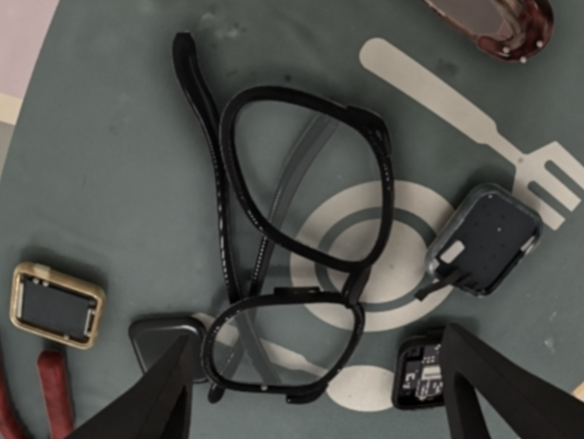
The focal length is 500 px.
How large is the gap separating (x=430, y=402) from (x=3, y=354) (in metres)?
0.218

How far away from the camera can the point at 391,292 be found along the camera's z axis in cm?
20.7

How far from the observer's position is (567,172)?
18.1 centimetres

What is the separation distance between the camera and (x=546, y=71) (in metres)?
0.161

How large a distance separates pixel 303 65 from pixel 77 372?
17.9 centimetres

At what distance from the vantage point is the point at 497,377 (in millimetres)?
106

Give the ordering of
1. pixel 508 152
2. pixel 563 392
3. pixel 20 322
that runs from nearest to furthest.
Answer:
pixel 563 392 → pixel 508 152 → pixel 20 322

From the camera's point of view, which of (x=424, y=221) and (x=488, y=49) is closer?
(x=488, y=49)

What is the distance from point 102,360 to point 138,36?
150 mm

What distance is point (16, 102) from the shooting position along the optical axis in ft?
0.520

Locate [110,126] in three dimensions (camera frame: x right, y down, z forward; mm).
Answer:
(-63, -33, 166)

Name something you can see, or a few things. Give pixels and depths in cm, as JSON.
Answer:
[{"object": "gold watch case", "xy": [38, 310], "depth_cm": 19.5}, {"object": "black glasses", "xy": [304, 145], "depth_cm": 16.5}]

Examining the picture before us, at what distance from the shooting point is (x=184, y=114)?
16.6 centimetres

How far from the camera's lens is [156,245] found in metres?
0.191

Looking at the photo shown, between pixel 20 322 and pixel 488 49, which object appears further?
pixel 20 322

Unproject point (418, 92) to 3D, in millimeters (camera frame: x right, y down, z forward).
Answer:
(43, -44, 165)

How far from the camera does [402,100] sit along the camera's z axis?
16.7 centimetres

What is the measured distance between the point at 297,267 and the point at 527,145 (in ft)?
0.335
